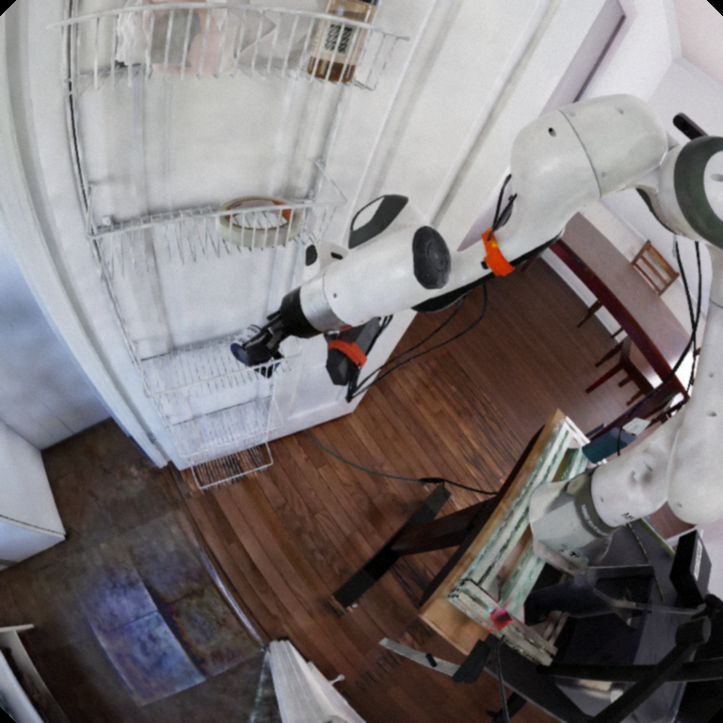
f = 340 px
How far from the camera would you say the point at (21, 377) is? 0.68 m.
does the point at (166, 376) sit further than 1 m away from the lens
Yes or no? No.
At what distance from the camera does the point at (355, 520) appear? 1.25 m.
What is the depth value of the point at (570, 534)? 0.44 m.
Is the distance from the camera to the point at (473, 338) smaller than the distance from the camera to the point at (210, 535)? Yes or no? No.
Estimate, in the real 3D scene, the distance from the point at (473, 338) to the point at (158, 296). 1.86 m.
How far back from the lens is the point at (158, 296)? 0.47 m.
